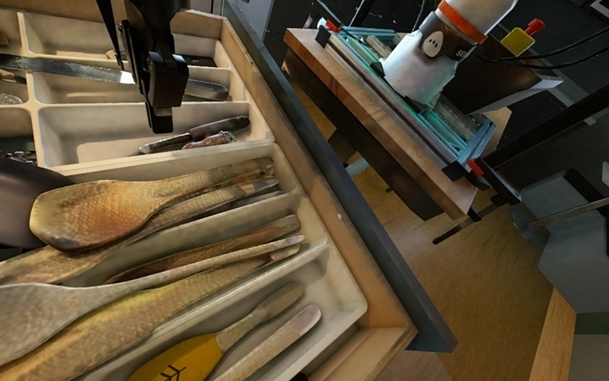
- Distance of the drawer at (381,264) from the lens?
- approx. 28.1 cm
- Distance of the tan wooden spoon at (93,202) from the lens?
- approx. 21.5 cm
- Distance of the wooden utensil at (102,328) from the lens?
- approx. 17.8 cm
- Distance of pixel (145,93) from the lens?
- approx. 22.2 cm
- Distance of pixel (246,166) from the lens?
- approx. 34.3 cm
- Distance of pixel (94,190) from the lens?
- approx. 21.9 cm
